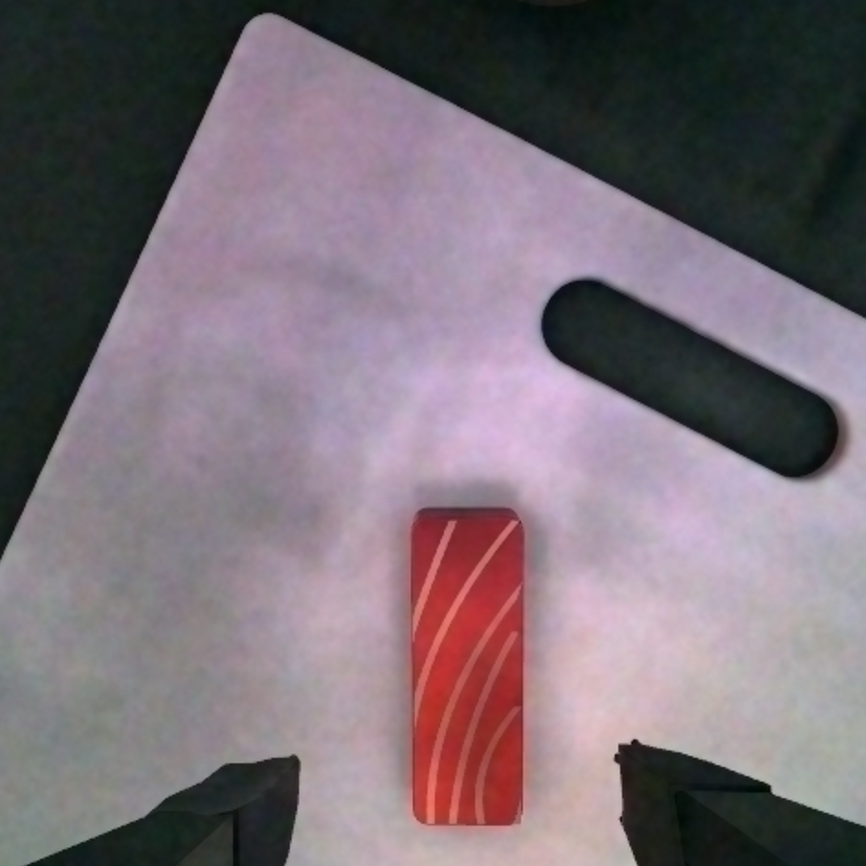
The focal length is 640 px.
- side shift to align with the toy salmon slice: Right 0.006 m.
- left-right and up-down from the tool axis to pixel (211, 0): Left 0.060 m, then up 0.164 m.
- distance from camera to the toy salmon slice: 0.149 m.
